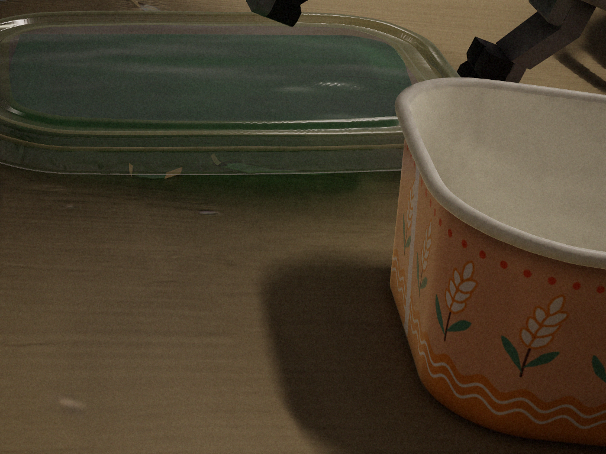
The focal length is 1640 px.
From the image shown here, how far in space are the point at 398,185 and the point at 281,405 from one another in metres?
0.156

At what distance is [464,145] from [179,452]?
150 mm

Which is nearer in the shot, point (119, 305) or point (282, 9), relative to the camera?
point (119, 305)

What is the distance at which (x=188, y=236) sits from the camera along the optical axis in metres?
0.463

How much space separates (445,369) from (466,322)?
0.016 meters

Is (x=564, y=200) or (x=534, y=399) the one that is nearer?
(x=534, y=399)

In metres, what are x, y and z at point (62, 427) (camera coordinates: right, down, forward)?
(-0.053, 0.044, 0.361)

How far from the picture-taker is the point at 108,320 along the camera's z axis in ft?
1.343

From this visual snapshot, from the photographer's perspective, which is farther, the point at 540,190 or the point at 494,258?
the point at 540,190

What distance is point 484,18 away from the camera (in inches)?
28.73

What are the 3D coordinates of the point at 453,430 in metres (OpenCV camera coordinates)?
(0.036, 0.049, 0.392)

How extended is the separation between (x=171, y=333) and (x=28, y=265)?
0.153 ft

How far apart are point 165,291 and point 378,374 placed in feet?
0.202

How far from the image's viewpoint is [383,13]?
70.6cm

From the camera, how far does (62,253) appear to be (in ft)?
1.439

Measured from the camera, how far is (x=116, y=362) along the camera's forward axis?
1.283ft

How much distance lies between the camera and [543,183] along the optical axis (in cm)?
47.7

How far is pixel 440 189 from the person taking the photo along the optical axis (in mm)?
383

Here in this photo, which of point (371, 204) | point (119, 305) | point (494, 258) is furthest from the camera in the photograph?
point (371, 204)

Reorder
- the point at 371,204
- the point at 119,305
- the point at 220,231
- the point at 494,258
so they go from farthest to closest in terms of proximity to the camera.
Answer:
the point at 371,204, the point at 220,231, the point at 119,305, the point at 494,258

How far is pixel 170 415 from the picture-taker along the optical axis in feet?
1.227

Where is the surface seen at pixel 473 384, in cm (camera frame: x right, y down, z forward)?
(4.1, 3.8, 39.2)

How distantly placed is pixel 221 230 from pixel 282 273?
29mm
